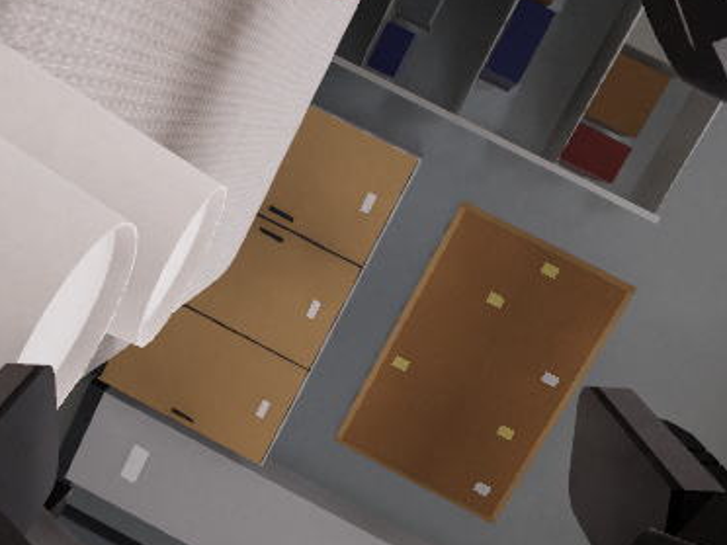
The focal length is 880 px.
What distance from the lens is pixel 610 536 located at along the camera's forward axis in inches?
5.05

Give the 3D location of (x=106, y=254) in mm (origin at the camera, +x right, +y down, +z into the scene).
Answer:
(-56, -4, 185)

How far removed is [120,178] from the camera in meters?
0.23

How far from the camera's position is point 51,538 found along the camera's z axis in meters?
0.60

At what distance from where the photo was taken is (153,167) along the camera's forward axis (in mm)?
232

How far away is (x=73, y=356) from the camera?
0.637 feet

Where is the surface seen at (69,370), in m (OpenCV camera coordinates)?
(-0.067, 0.022, 0.193)

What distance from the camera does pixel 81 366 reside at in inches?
7.63

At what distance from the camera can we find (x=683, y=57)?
1.572 feet

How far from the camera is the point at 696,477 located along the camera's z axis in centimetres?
11.2

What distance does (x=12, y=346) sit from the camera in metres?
0.14
